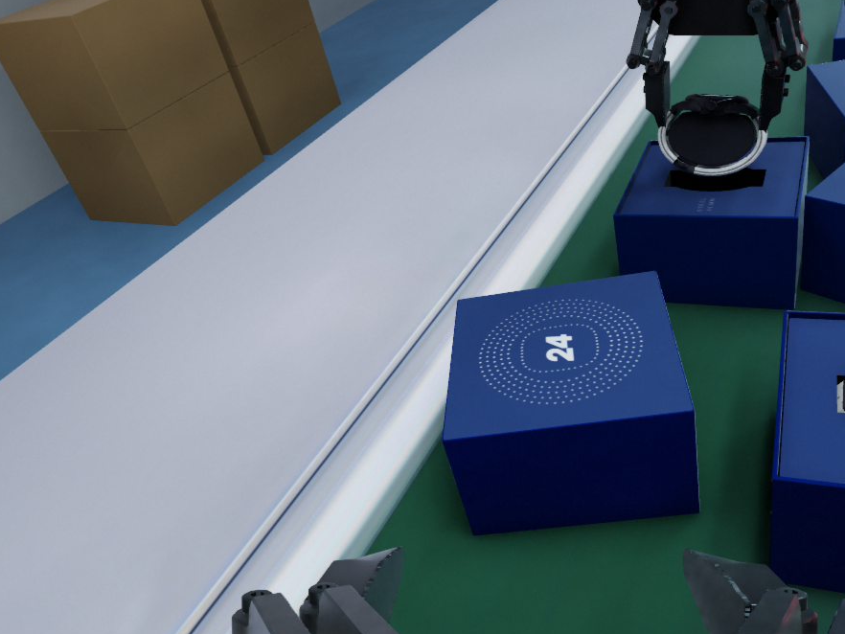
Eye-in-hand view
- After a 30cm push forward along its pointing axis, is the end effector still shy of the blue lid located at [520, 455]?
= No.
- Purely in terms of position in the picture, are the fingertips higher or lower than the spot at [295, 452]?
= Lower.
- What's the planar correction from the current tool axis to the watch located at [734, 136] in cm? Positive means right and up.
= (14.4, 19.5)
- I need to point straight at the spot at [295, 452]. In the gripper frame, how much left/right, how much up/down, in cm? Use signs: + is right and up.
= (-15.4, -2.0)
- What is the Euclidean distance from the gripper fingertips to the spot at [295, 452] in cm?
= 31.5
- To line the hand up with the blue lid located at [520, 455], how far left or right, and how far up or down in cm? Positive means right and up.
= (-0.5, 0.1)
